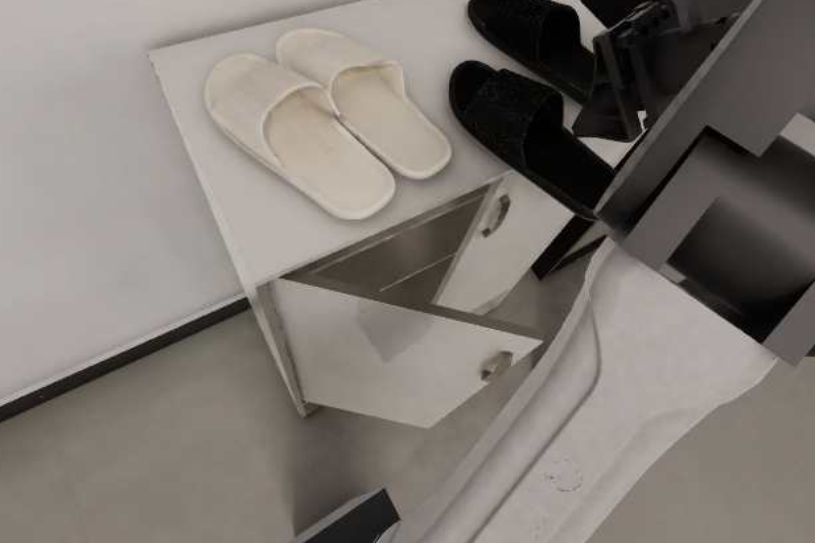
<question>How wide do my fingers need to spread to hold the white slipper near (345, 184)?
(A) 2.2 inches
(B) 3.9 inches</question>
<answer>(B)</answer>
